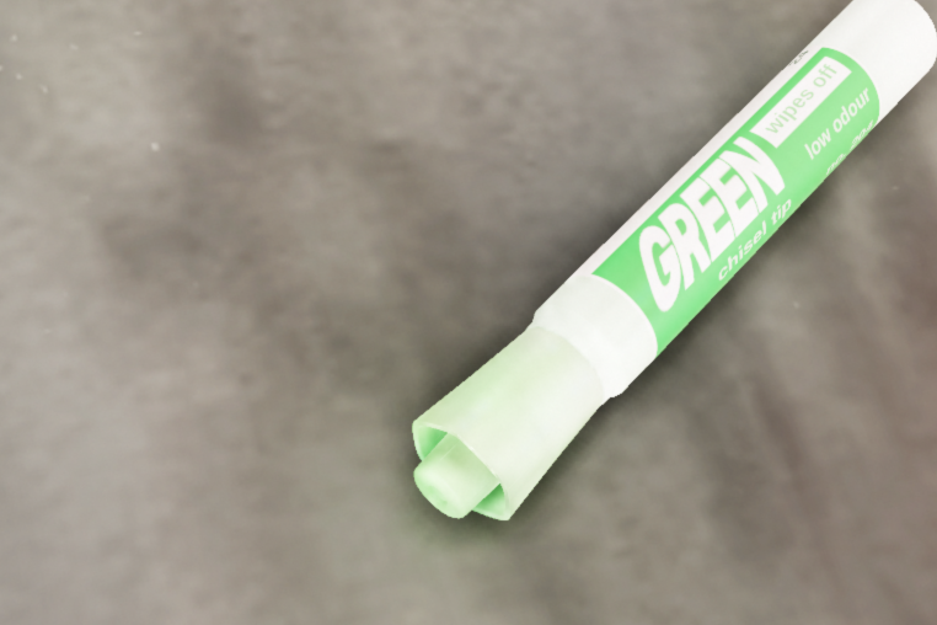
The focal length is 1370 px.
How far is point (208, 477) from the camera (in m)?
0.198
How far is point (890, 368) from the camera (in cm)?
22.6
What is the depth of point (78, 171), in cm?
21.3
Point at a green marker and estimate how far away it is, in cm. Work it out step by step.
Pixel: (656, 303)
Endpoints: (702, 147), (780, 226)
Size in the image = √((780 − 702)² + (226 − 147)²) = 111 px
Physical size ≈ 1.8 cm
Distance = focal length × physical size ÷ size in the image = 1370 × 1.8 ÷ 111 = 22.2 cm
